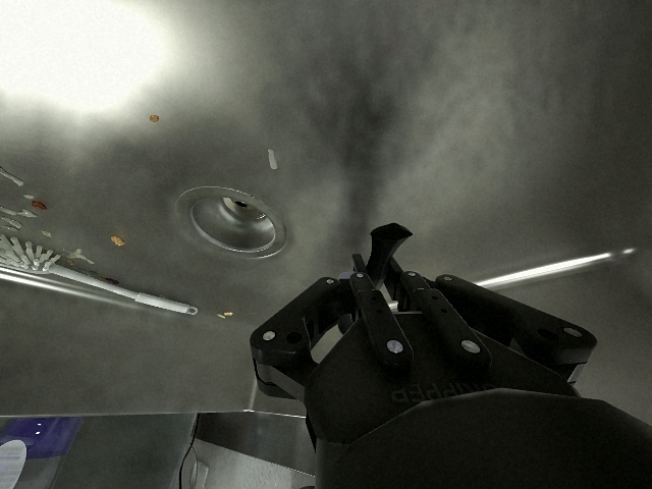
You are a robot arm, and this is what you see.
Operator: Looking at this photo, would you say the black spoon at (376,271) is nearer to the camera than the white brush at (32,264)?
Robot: yes
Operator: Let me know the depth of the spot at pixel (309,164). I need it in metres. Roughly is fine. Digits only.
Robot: 0.15
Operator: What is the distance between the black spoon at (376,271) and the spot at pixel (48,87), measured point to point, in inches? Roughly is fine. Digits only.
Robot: 9
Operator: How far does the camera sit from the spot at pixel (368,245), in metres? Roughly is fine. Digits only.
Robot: 0.23
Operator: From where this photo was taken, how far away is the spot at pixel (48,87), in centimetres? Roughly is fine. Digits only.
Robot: 11
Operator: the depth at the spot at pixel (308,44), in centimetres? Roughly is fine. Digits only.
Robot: 10
